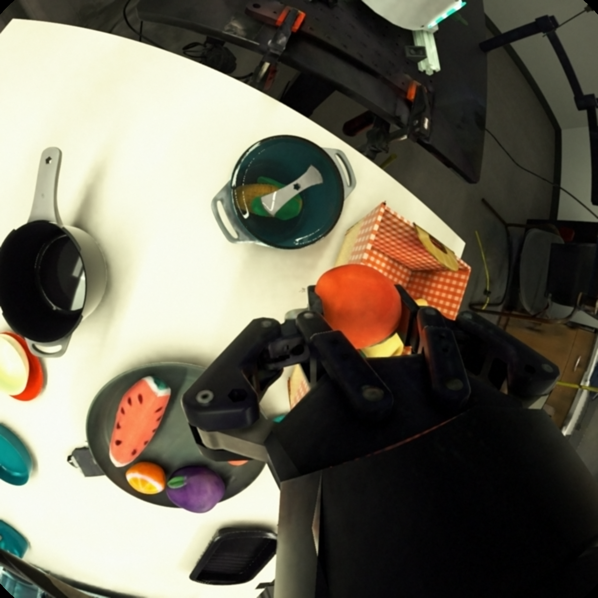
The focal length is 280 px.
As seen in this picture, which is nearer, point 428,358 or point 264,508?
point 428,358

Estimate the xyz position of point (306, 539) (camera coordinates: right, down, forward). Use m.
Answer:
(0.001, 0.043, 0.039)

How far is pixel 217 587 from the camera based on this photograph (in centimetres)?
43.2

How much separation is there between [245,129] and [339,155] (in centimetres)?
12.6

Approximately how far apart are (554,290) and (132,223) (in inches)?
77.13

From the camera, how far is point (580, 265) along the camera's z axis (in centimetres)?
105.7

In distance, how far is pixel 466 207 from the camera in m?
1.493

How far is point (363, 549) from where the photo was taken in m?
0.028

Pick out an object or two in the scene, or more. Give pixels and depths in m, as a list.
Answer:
- blue pot [227,202]: 0.237 m
- chair [557,274]: 1.204 m
- black baking tray [245,560]: 0.432 m
- red watermelon slice [146,403]: 0.260 m
- black pot [32,257]: 0.223 m
- orange plush fruit [152,476]: 0.290 m

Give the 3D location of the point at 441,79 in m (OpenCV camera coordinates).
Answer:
(0.248, -0.382, 0.346)

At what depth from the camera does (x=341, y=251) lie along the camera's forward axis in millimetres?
363

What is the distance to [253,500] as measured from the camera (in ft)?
1.331

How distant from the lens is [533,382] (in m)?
0.073

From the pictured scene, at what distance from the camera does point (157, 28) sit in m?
0.725

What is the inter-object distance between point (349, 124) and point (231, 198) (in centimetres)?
36.0

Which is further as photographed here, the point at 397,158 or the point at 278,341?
the point at 397,158

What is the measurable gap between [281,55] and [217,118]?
0.378 feet
